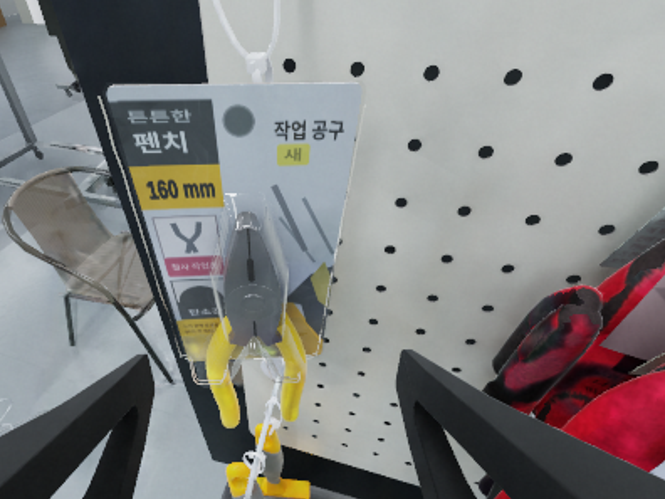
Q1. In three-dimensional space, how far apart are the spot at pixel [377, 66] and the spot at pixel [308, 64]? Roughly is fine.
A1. 0.03 m

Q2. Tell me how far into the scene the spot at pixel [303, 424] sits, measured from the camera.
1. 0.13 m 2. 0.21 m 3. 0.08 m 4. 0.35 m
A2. 4

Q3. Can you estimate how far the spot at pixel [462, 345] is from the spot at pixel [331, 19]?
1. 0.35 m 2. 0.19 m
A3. 2

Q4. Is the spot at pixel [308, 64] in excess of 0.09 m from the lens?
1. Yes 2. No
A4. 1

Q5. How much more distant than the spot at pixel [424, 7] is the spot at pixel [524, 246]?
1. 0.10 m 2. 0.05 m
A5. 2

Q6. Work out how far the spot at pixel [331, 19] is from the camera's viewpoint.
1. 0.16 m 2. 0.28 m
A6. 1

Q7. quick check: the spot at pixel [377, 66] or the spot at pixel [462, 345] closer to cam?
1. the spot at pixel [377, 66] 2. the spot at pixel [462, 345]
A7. 1

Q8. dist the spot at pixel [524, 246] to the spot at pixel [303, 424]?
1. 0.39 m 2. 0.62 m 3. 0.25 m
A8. 3

